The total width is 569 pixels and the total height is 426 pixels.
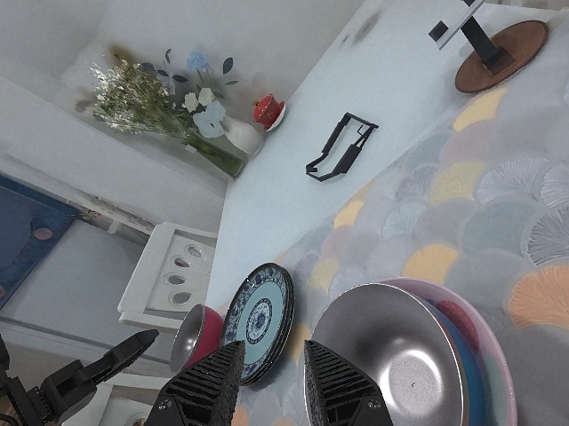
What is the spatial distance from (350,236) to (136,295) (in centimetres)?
65.7

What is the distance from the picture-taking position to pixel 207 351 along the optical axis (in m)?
0.489

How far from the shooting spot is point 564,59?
269 mm

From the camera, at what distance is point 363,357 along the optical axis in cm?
24.6

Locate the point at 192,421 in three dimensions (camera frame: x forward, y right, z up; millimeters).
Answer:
(105, -34, -76)

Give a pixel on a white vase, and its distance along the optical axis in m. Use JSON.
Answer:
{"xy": [251, 141], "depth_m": 0.993}

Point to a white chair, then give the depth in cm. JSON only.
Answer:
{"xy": [167, 245], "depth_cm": 94.1}

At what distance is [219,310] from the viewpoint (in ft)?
2.056

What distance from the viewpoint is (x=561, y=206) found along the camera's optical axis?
0.215 metres

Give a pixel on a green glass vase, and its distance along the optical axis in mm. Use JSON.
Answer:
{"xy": [230, 163], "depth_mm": 1020}

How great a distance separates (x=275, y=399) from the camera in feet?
1.181

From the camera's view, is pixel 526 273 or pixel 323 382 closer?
pixel 323 382

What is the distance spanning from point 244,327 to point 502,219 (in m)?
0.388

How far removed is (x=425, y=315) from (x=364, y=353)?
0.227 ft

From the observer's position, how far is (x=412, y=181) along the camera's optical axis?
0.348m

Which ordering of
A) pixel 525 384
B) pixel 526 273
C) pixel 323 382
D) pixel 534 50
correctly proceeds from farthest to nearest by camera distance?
pixel 534 50 > pixel 526 273 > pixel 525 384 > pixel 323 382

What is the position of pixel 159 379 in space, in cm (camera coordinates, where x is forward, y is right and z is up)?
(67.2, -29.2, -38.9)

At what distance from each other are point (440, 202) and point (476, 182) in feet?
0.123

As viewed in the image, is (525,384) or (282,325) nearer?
(525,384)

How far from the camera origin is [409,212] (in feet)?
1.082

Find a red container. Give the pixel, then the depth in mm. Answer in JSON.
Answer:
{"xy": [267, 98], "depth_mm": 916}
